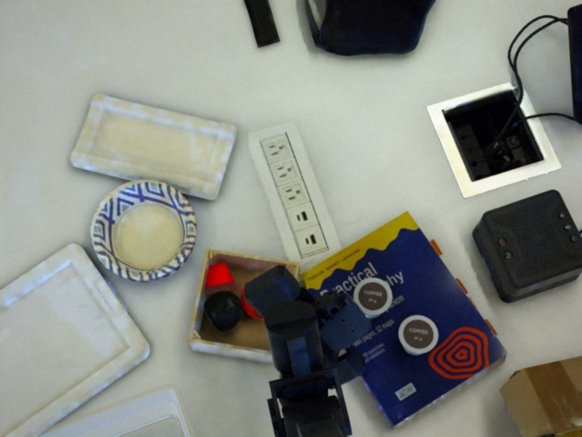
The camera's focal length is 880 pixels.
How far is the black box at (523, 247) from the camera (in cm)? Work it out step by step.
Real size ≈ 13.5 cm
Opposite edges: (484, 262), (577, 229)
Size in the image = sqrt((577 - 484)^2 + (262 - 229)^2) = 99 px
Depth = focal length * real size / size in the image = 880 * 13.5 / 99 = 120.0 cm
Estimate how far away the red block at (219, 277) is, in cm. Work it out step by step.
Real size ≈ 3.6 cm
Opposite edges: (206, 280), (231, 275)
Size in the image = sqrt((231 - 206)^2 + (280 - 275)^2) = 25 px
Depth = focal length * real size / size in the image = 880 * 3.6 / 25 = 126.7 cm
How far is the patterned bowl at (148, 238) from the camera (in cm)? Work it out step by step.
Real size ≈ 15.1 cm
Opposite edges: (90, 230), (196, 230)
Size in the image = 196 - 90 = 106 px
Depth = focal length * real size / size in the image = 880 * 15.1 / 106 = 125.4 cm
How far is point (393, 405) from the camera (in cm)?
115.1
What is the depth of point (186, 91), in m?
1.36
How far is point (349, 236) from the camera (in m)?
1.28
